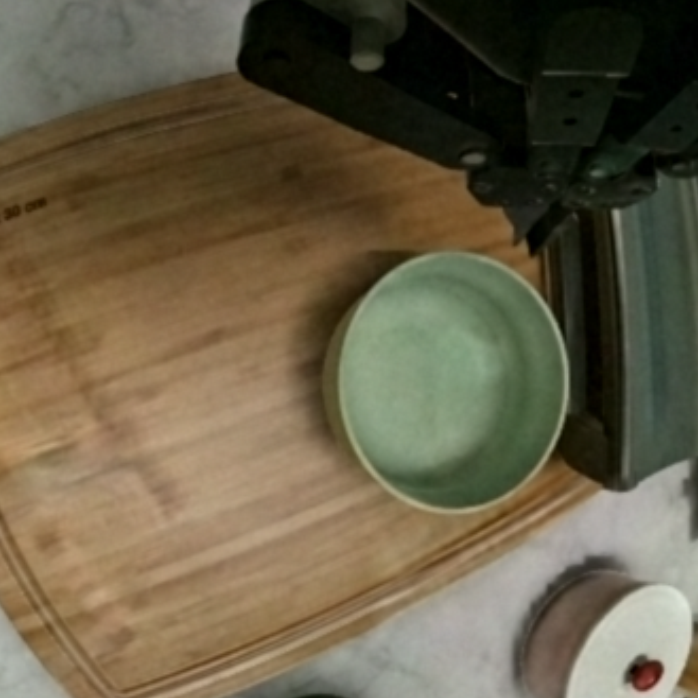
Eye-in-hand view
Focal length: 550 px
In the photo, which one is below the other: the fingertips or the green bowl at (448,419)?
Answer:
the green bowl at (448,419)
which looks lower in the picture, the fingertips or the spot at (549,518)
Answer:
the spot at (549,518)
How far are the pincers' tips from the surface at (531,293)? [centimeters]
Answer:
5.8
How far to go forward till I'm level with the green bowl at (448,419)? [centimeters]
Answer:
9.5
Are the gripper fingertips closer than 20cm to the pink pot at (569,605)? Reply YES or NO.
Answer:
NO
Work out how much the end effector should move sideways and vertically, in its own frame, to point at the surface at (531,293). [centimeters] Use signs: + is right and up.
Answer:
(1.4, -1.6)
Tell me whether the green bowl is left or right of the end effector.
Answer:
left
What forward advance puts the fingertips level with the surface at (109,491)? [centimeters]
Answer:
2.8
